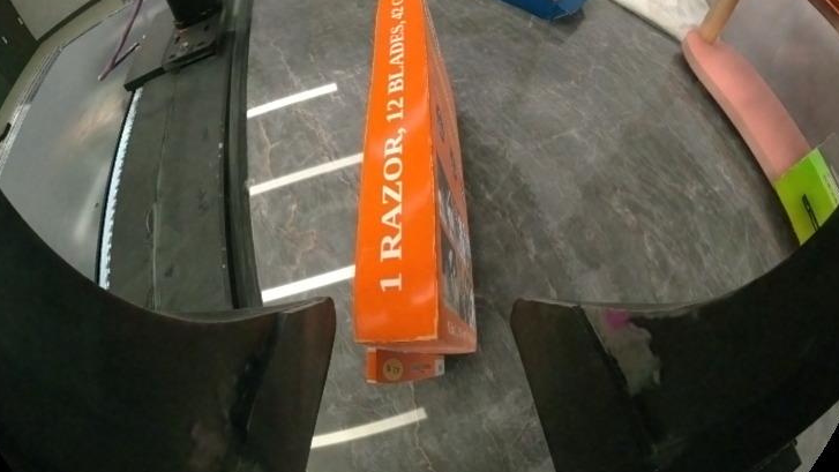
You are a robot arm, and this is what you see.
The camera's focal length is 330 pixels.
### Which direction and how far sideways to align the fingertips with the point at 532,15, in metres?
Right 0.132 m

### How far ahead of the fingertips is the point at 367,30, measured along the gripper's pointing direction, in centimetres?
27.0 cm

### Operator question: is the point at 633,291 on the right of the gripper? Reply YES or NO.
YES

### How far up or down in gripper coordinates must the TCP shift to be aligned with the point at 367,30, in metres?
Up 0.075 m

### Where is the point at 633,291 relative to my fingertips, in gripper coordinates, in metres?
Right 0.139 m, down 0.063 m, forward 0.052 m

